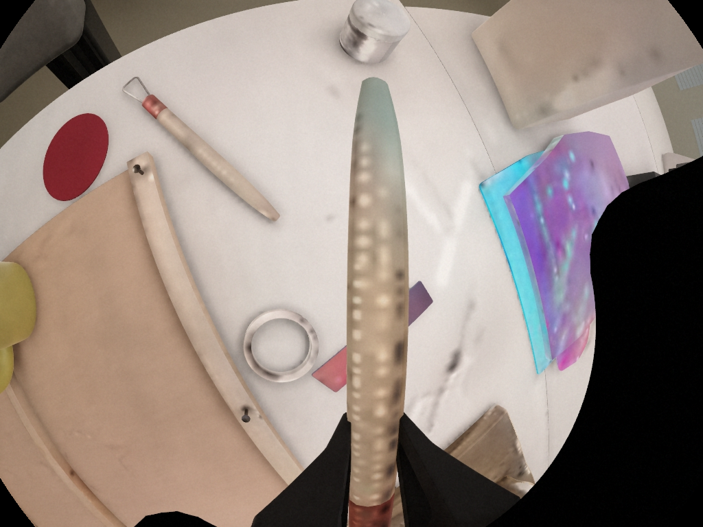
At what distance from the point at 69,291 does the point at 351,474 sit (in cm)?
27.0

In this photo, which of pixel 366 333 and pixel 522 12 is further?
pixel 522 12

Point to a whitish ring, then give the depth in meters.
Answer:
(268, 373), 0.218 meters

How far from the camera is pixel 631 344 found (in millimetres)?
11

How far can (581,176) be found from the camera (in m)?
0.33

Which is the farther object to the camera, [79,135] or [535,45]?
[535,45]

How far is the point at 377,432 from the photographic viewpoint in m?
0.10

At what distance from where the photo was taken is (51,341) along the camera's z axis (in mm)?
154

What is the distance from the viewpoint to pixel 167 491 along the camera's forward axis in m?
0.19

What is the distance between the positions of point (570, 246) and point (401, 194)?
374 millimetres

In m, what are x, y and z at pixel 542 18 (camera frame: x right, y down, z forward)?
(0.227, -0.291, 0.191)

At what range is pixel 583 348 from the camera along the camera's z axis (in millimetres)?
383

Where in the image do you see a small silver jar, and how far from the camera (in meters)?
[368, 51], 0.227 meters

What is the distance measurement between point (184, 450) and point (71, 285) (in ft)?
0.61

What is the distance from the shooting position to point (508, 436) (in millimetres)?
290

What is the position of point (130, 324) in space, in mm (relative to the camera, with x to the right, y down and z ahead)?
(-187, 52, 185)

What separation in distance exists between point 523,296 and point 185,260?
14.67 inches

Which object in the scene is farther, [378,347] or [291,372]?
[291,372]

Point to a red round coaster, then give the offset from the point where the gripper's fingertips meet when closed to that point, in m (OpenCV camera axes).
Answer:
(78, 138), offset (-0.271, -0.192, 0.044)

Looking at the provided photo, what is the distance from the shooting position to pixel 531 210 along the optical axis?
11.88 inches
